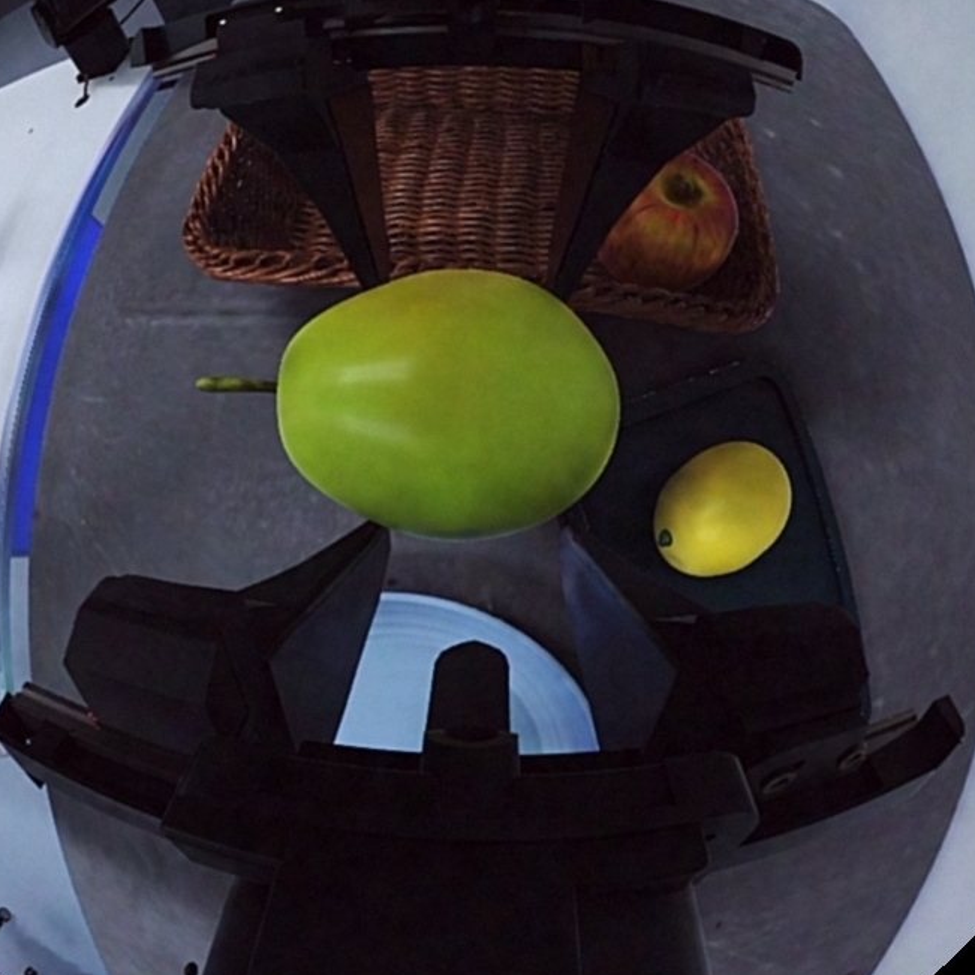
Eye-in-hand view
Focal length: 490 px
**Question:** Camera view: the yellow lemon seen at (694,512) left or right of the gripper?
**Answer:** Right, I think.

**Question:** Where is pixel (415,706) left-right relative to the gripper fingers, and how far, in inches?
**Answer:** That's 1.1 inches to the left.

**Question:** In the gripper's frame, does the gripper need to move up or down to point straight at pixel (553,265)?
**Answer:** In the gripper's own frame, the vertical direction toward pixel (553,265) is up.

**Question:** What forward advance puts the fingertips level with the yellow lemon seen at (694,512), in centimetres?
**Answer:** It's 4.9 centimetres.

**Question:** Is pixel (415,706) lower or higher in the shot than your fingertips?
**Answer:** Pixel (415,706) is lower in the shot.

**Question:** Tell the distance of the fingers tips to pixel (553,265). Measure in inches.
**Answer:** About 3.2 inches from pixel (553,265).

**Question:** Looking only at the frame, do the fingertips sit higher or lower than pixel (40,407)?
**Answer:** In the frame, the fingertips appear lower than pixel (40,407).

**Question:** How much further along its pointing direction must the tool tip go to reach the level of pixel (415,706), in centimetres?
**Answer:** About 3.8 centimetres along the axis.

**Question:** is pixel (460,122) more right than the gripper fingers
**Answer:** no

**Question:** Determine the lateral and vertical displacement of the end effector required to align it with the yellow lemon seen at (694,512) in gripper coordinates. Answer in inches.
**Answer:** Move 3.5 inches to the right and 0.8 inches down.

